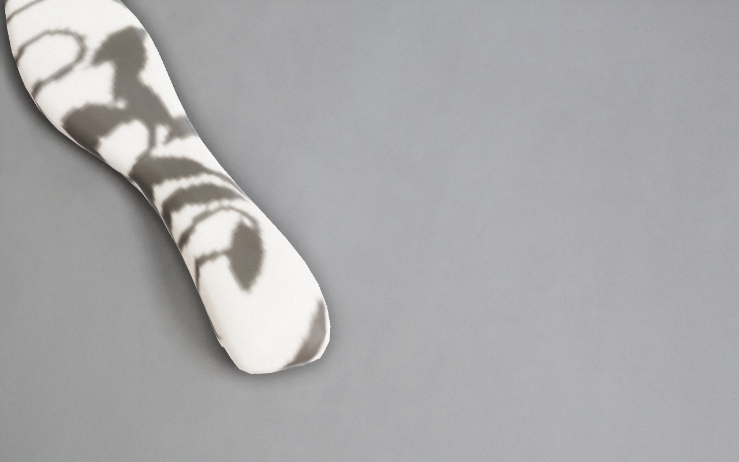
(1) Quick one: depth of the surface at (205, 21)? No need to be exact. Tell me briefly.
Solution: The depth at the surface at (205, 21) is 16 inches.
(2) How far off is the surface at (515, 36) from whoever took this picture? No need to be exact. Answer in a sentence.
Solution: Judging by eye, the surface at (515, 36) is 16 inches from the camera.
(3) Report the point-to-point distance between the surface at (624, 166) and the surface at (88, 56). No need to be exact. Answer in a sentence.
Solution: The distance from the surface at (624, 166) to the surface at (88, 56) is 6 inches.
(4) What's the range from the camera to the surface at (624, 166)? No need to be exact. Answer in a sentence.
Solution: The camera sees the surface at (624, 166) at a depth of 16 inches.
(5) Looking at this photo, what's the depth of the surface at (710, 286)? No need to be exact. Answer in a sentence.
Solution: Seen from the camera, the surface at (710, 286) lies at a depth of 16 inches.
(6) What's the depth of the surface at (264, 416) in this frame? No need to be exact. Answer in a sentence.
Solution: The range from the camera to the surface at (264, 416) is 14 inches.
